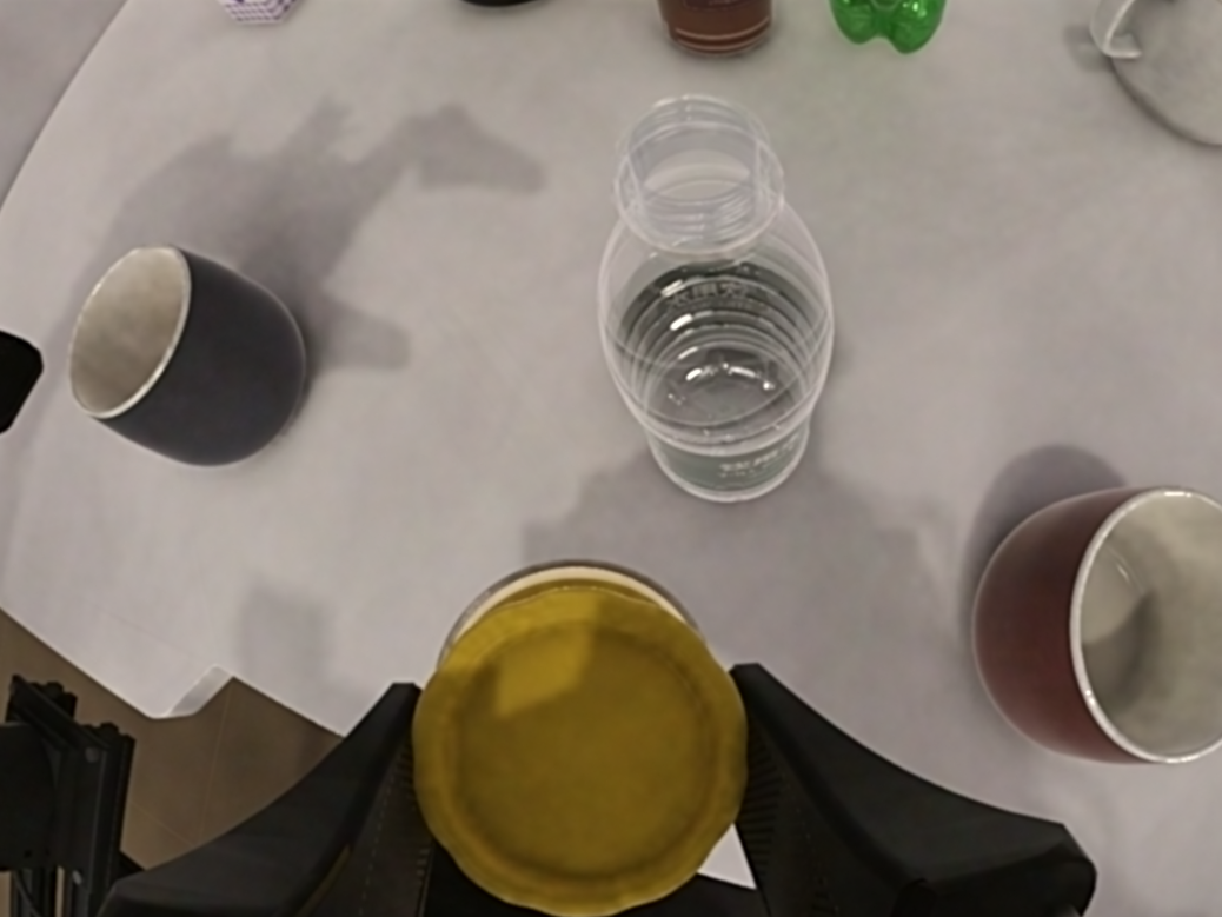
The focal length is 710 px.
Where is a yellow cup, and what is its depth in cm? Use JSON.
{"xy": [570, 733], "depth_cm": 10.2}
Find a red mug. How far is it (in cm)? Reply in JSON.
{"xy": [1117, 572], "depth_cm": 22.9}
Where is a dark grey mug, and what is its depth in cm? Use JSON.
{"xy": [168, 377], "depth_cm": 23.5}
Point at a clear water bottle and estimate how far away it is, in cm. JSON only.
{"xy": [684, 339], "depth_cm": 13.7}
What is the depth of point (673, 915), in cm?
78.6
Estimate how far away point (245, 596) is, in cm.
31.2
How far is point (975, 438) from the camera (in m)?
0.252
